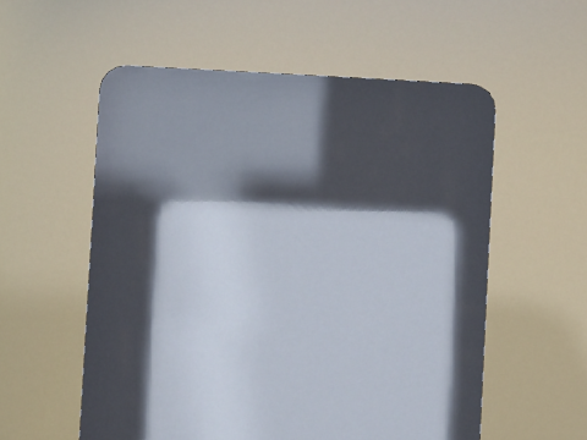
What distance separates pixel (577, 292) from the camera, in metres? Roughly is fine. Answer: 0.09
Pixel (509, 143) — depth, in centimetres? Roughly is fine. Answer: 10
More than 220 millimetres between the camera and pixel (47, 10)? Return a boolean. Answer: False
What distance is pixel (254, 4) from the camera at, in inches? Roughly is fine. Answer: 4
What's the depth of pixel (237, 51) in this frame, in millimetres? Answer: 95
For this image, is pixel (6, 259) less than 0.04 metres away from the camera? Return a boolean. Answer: False
